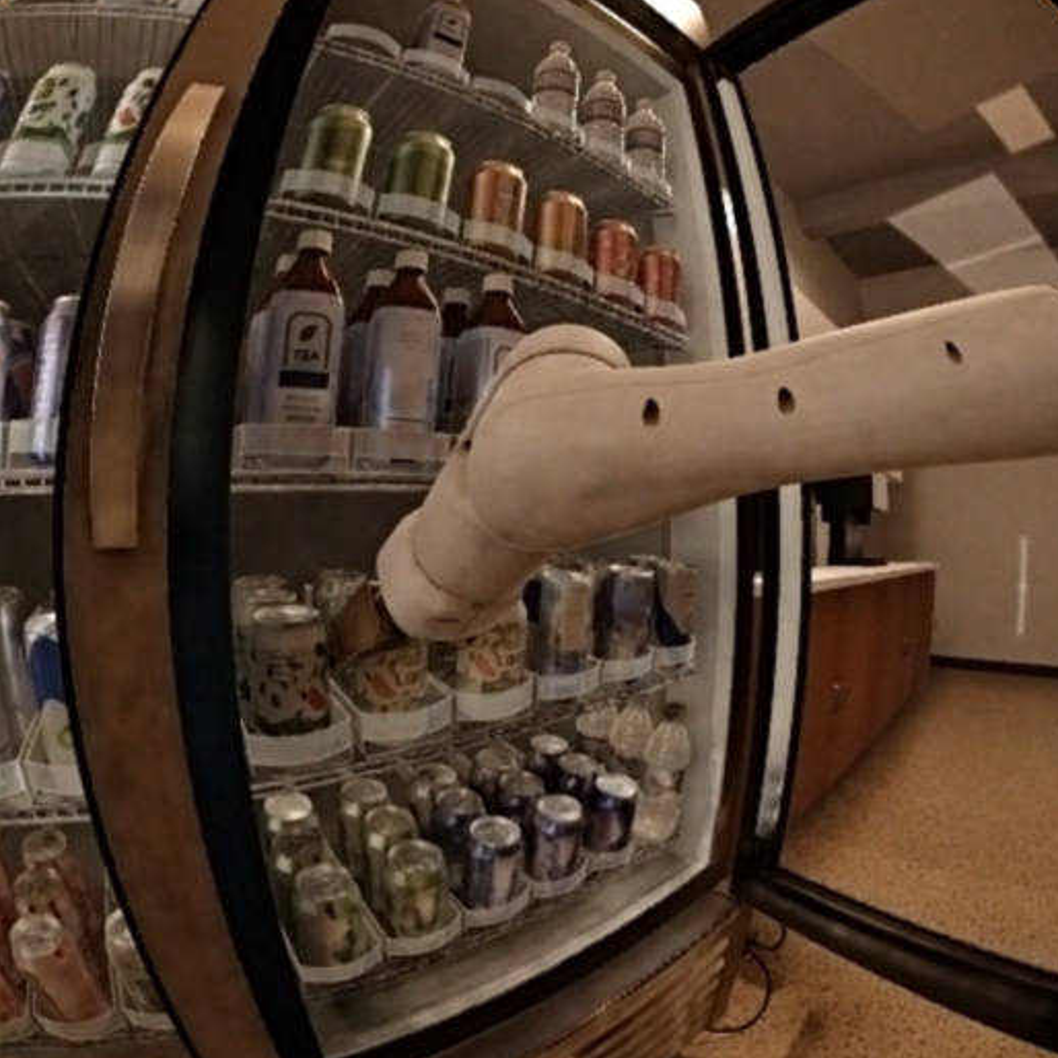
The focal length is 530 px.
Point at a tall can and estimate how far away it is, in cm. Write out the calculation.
Location: (569, 618)
Opposite edges: (561, 674), (568, 570)
Span in the image = sqrt((568 - 561)^2 + (674 - 570)^2) = 104 px
True span: about 11.0 cm
Distance = focal length * true span / span in the image = 530 * 11.0 / 104 = 56.1 cm
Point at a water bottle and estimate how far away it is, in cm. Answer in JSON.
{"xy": [639, 145], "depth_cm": 63.1}
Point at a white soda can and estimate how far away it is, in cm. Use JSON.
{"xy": [287, 678], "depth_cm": 35.9}
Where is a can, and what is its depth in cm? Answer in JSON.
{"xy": [552, 849], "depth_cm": 55.0}
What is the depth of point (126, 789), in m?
0.215
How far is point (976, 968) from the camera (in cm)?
31.6
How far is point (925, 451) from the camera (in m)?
0.174
